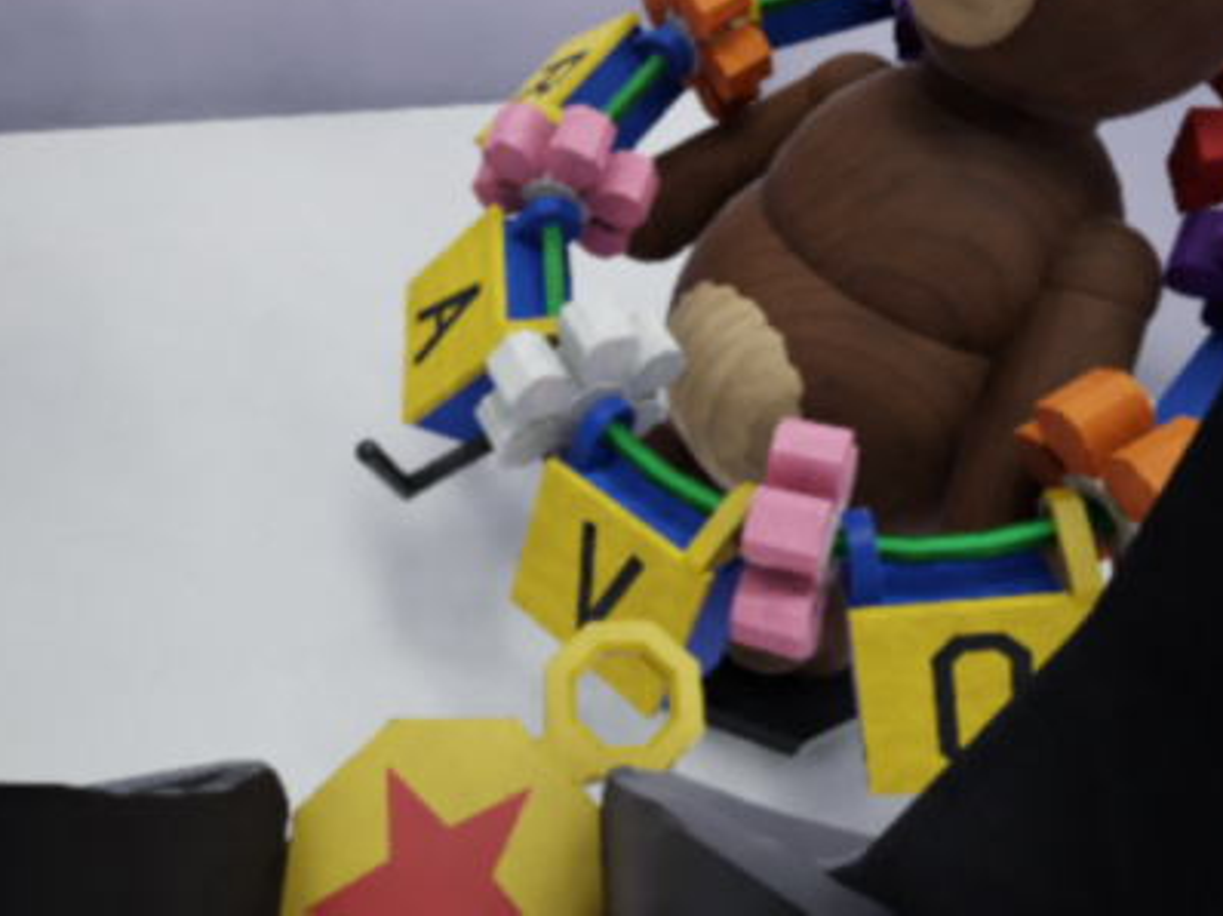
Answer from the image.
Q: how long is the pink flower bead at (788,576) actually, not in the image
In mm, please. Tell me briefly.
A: It measures roughly 41 millimeters.
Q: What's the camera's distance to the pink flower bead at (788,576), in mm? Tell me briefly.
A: I'd estimate 170 millimeters.
